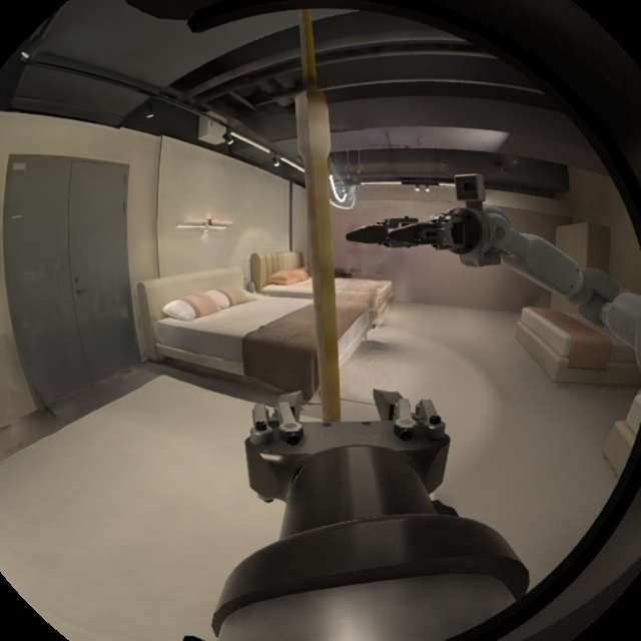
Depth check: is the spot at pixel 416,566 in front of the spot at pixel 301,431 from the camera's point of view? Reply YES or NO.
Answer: YES
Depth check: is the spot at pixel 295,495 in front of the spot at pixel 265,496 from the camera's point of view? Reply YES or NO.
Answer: YES
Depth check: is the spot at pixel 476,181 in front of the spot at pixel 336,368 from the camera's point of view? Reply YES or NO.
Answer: NO
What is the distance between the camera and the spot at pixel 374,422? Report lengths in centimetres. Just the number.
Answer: 13.6
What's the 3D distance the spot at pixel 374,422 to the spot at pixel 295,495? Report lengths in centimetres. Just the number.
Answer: 7.3
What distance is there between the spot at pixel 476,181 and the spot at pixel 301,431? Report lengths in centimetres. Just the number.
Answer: 40.7
